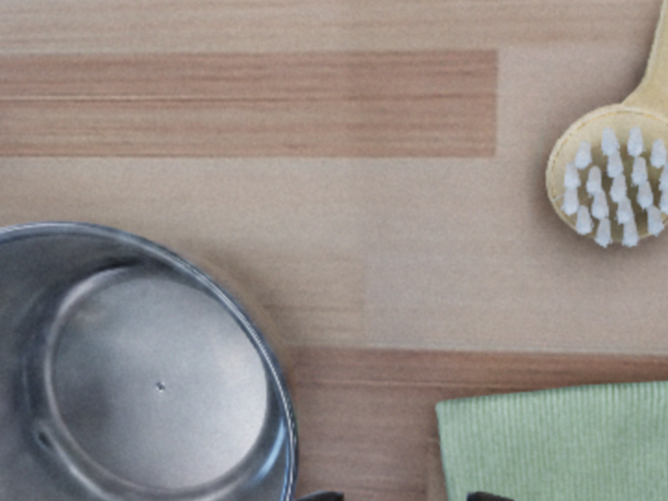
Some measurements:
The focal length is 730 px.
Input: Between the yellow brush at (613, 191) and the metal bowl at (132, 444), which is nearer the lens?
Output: the yellow brush
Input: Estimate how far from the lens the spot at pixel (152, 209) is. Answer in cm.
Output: about 23.8 centimetres
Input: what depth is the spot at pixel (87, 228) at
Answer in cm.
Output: about 19.0 centimetres
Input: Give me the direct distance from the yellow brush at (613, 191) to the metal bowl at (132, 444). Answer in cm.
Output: about 17.5 centimetres
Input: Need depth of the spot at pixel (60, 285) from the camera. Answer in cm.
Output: about 24.3 centimetres
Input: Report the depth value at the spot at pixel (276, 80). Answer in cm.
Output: about 22.5 centimetres
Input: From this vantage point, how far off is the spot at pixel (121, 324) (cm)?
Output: about 24.4 centimetres
